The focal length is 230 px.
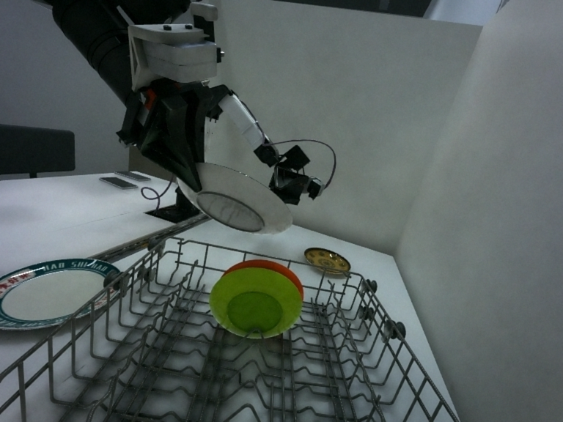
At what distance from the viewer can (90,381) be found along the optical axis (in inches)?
11.34

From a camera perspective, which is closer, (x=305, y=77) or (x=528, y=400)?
(x=528, y=400)

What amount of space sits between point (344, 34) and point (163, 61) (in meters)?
0.930

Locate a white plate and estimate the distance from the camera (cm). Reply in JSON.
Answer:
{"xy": [229, 202], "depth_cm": 31.7}

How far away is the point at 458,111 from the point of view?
2.476 feet

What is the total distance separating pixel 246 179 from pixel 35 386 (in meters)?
0.353

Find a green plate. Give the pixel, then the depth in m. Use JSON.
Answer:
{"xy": [251, 296], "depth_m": 0.359}

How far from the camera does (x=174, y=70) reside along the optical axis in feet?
0.572

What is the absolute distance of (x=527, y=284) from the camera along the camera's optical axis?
1.087ft

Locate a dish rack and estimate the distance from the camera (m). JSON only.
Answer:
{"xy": [389, 332], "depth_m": 0.390}

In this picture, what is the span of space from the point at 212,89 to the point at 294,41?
0.443m

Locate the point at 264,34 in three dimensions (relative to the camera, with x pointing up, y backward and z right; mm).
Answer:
(701, -933, -68)

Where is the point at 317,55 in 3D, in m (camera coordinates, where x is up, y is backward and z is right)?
(0.598, -0.901, 0.137)

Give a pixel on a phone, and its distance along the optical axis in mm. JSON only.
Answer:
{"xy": [117, 181], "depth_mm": 1010}

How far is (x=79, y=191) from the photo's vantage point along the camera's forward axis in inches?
32.93

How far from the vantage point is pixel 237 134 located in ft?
3.459

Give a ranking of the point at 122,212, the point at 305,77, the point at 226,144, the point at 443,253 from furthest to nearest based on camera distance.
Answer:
the point at 226,144 → the point at 305,77 → the point at 122,212 → the point at 443,253

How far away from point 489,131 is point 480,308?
15.98 inches

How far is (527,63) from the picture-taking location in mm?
483

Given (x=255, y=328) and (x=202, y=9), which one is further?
(x=255, y=328)

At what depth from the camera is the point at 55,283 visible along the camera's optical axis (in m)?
0.423
